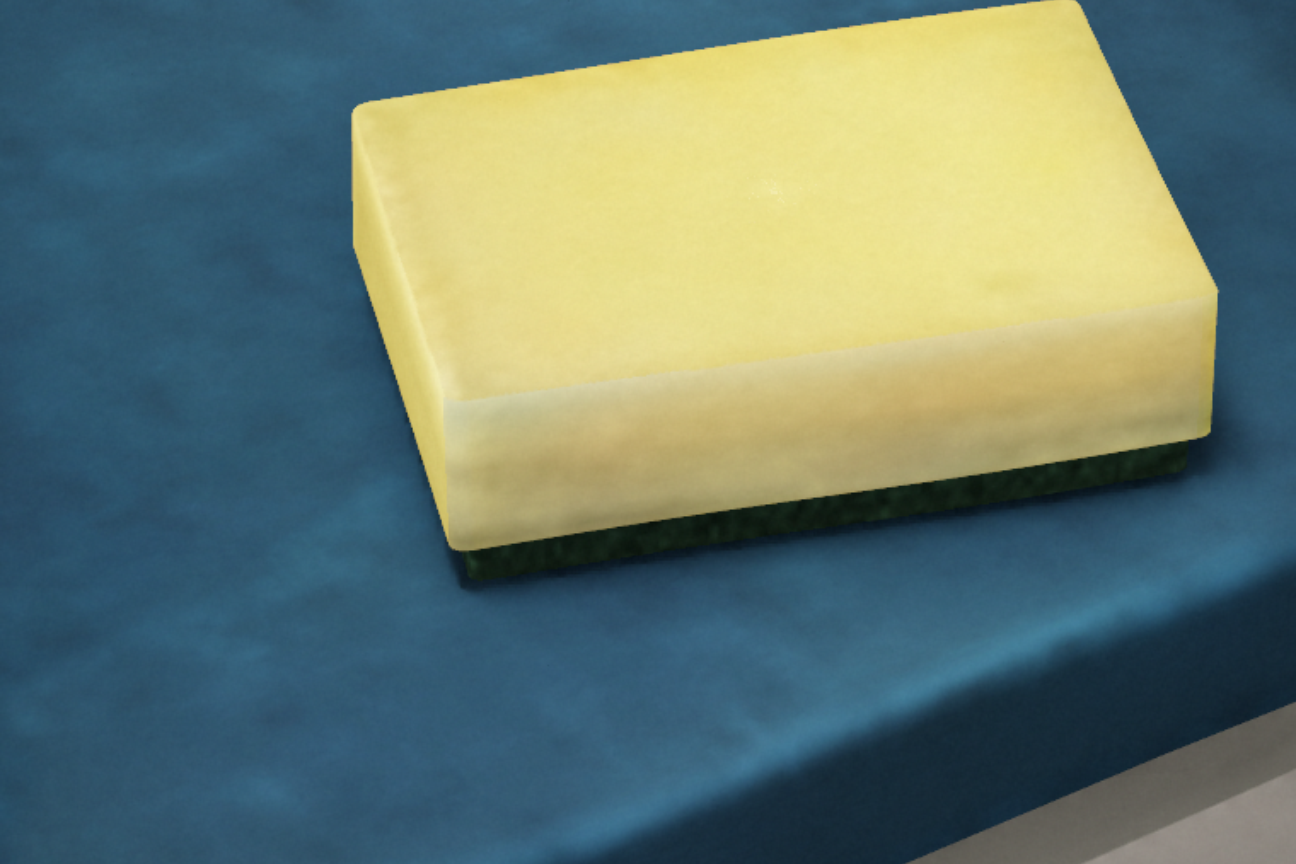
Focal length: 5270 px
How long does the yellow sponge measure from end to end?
~4.0 inches
